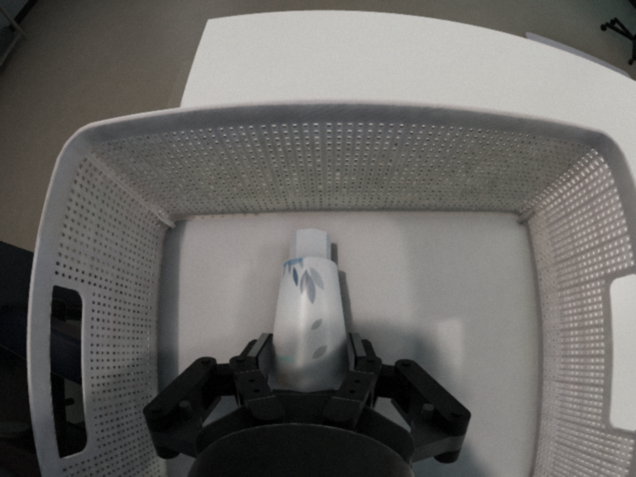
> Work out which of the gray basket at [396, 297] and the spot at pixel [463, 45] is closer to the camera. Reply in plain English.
Of the two, the gray basket at [396, 297] and the spot at pixel [463, 45], the one nearest the camera is the gray basket at [396, 297].
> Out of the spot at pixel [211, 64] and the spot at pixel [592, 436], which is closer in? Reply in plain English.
Looking at the spot at pixel [211, 64] and the spot at pixel [592, 436], what sits nearer the lens is the spot at pixel [592, 436].
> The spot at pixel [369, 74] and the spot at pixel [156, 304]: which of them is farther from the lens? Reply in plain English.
Of the spot at pixel [369, 74] and the spot at pixel [156, 304], the more remote from the camera is the spot at pixel [369, 74].
